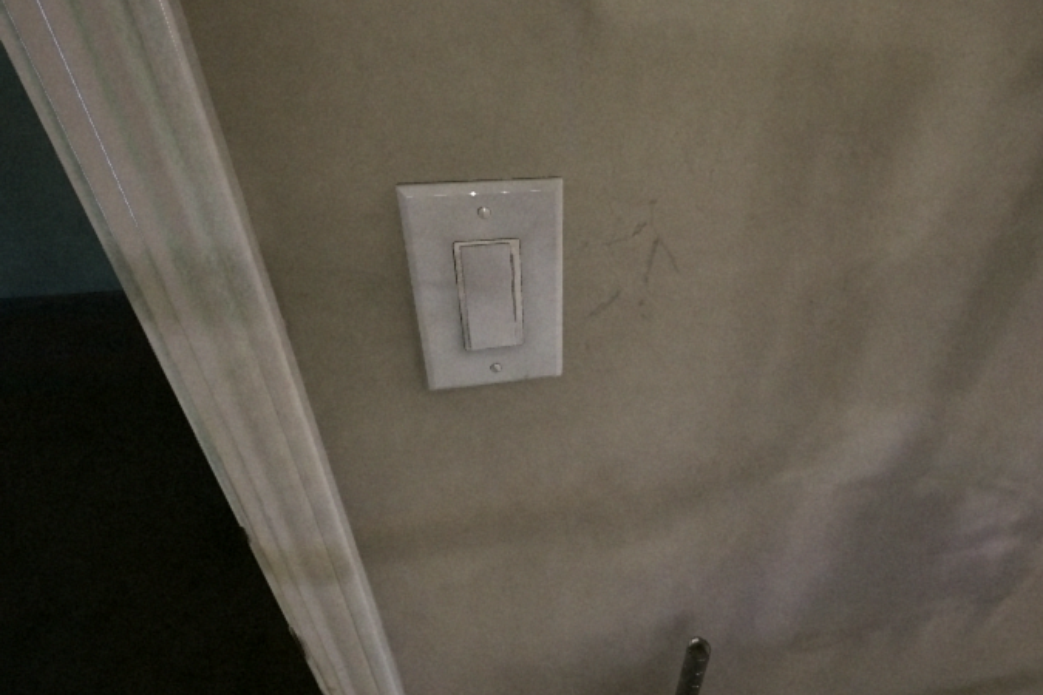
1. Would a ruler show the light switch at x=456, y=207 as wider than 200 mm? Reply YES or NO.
NO
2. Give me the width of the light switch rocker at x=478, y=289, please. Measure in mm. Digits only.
25
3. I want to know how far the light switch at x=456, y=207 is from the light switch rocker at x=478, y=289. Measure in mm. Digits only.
45
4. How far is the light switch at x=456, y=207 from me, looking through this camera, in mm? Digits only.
288
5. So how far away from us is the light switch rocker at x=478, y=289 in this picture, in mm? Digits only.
314
